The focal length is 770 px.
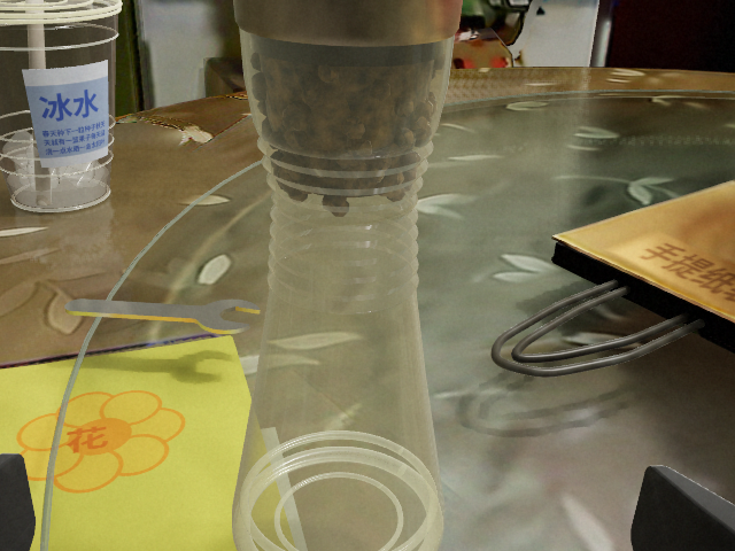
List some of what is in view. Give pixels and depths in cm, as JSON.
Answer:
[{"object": "silver wrench", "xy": [185, 313], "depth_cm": 31.3}, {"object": "clear plastic cup", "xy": [68, 162], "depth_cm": 45.8}]

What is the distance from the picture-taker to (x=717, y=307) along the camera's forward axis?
1.007 feet

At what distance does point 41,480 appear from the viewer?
0.853ft

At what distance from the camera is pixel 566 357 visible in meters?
0.292

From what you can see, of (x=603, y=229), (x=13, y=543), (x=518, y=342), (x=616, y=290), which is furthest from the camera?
(x=603, y=229)

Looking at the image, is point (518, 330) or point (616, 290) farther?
point (616, 290)

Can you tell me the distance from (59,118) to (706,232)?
35.4 cm

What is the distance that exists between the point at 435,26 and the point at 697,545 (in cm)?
9.5

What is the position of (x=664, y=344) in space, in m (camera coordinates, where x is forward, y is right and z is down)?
(0.299, 0.116, 0.027)

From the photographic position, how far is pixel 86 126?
0.454m

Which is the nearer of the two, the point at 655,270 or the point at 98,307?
the point at 98,307

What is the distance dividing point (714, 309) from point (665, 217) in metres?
0.099

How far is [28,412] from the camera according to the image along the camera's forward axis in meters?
0.294

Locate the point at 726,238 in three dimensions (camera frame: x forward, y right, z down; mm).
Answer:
(371, 174, -18)

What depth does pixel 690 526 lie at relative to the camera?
3.83 inches

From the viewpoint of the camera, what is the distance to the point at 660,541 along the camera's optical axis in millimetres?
106

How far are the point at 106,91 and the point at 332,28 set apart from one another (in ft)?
1.191

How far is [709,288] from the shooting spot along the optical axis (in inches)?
12.66
